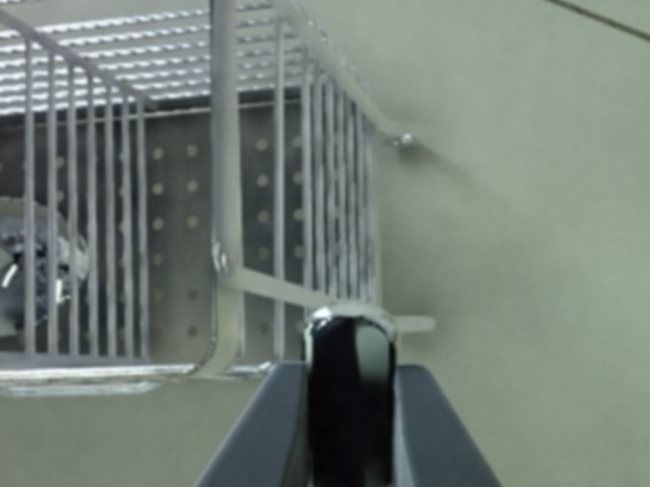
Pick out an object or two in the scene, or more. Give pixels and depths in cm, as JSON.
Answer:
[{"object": "wire basket", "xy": [203, 225], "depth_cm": 30.3}]

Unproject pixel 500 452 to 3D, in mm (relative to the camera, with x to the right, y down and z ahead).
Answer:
(49, 59, 296)

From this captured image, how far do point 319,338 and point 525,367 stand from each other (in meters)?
0.201

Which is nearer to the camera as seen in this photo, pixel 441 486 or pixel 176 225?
pixel 441 486

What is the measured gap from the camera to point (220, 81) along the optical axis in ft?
0.542

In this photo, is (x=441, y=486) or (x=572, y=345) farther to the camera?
(x=572, y=345)

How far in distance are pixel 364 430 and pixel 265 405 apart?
0.059ft

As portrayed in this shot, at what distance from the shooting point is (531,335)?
297mm

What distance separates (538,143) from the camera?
0.304 m

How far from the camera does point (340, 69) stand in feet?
0.785

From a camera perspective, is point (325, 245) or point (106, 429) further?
point (106, 429)

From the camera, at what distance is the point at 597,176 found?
0.978 ft

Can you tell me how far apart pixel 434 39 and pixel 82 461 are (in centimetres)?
16.9

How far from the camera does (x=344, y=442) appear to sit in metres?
0.110

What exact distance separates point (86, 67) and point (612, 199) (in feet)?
0.486

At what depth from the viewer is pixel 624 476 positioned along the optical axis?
0.939 ft

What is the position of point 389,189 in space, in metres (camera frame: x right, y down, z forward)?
(0.019, -0.016, 0.314)

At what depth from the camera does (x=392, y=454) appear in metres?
0.112
